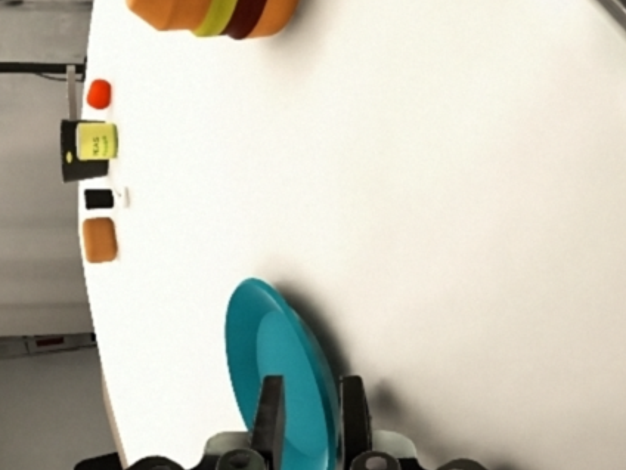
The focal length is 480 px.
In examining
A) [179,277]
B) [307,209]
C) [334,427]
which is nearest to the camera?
[334,427]

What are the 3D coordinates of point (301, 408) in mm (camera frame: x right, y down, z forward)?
(-5, 73, 195)

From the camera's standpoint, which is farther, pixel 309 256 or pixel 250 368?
pixel 250 368

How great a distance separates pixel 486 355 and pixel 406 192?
1.91 inches

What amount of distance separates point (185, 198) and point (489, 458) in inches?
10.01

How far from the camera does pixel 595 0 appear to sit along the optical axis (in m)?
0.074

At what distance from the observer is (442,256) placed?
12.1 centimetres

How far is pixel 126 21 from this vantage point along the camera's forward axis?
19.05 inches

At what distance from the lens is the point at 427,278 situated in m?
0.127

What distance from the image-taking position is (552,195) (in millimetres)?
91

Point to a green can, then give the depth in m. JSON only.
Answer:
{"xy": [96, 145], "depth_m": 0.545}

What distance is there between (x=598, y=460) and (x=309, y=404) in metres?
0.123

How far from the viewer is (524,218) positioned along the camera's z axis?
0.098 metres

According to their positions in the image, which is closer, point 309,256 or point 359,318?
point 359,318

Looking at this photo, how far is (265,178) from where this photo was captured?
0.672 ft

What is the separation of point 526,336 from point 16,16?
1.843 metres

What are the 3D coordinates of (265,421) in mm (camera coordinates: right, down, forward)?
(-13, 52, 126)

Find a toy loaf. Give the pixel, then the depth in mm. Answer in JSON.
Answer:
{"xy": [93, 229], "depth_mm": 624}

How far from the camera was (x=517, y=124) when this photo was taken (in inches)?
3.77
